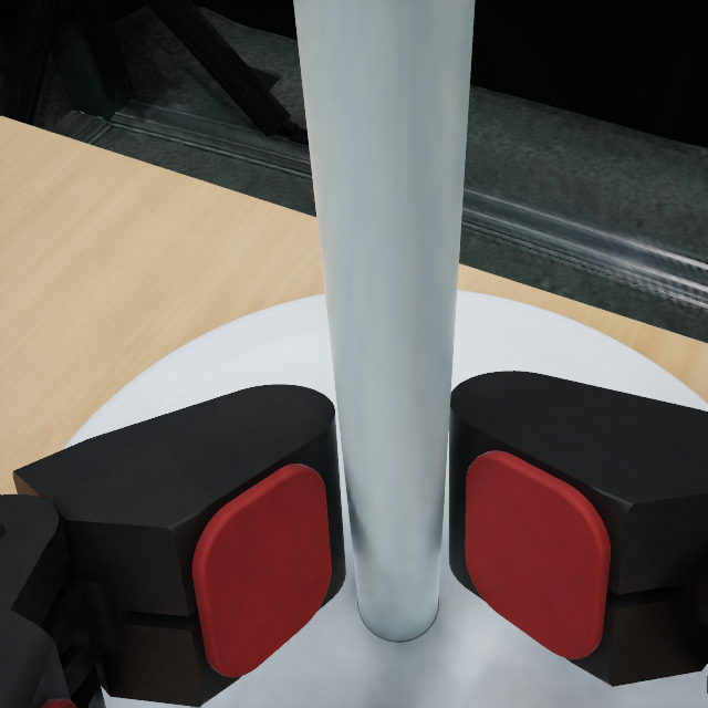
Looking at this photo, what's the depth of the spot at (331, 560), in inches? No need to be exact.
6
Tell me the depth offset from the spot at (177, 264) to the spot at (705, 226). (Unit: inches) No need to be exact.
34
How far would I have to move to get from the spot at (331, 560) to the spot at (177, 264) in a straight line, in inches? No need to be exact.
7
In this picture, how far from the camera is the spot at (178, 418), in inches? No need to be exact.
6
Tell me the distance between the camera and the spot at (325, 516). (Unit: inches) No need to be exact.
6
